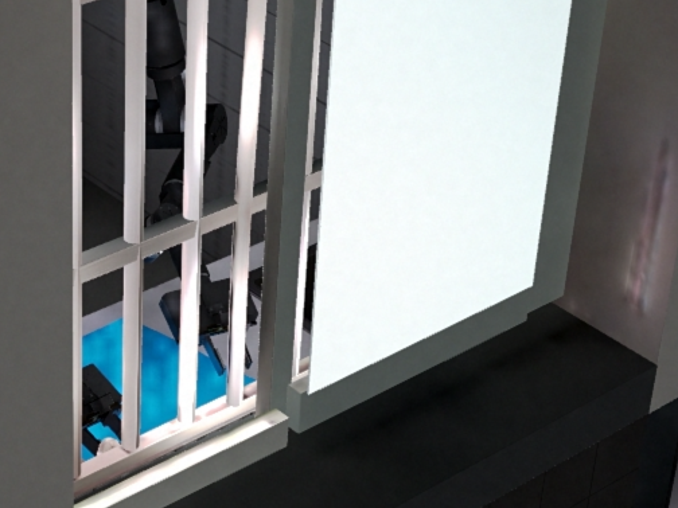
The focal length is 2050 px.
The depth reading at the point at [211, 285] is 11.0 feet.
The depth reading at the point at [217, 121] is 12.1 feet.
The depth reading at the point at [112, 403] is 10.0 feet.
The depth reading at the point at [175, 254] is 11.1 feet.
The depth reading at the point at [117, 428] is 10.1 feet.
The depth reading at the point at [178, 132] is 12.1 feet.
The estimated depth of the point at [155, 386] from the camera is 11.2 feet.
